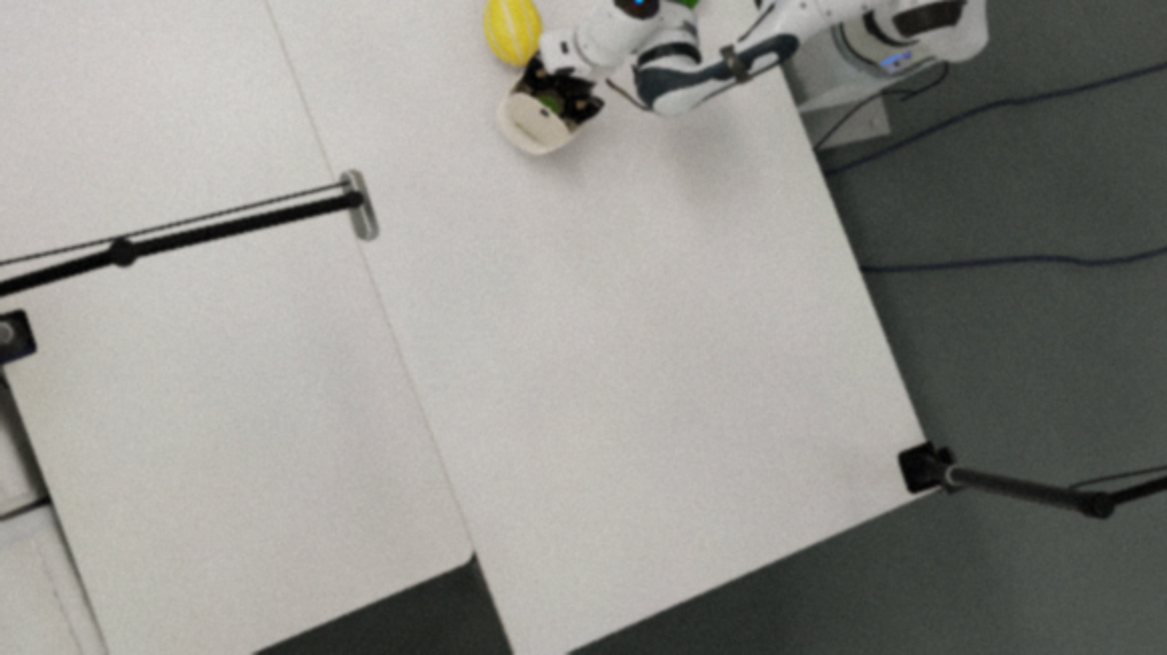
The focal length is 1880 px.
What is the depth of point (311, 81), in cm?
314.1
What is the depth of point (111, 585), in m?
2.983
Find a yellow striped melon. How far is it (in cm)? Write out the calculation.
Pixel: (523, 27)
Edges: (483, 25), (542, 25)
Size in the image = 542 - 483 = 59 px
True size: about 9.8 cm
Depth = focal length * true size / size in the image = 1880 * 9.8 / 59 = 312.3 cm
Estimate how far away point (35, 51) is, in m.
3.054
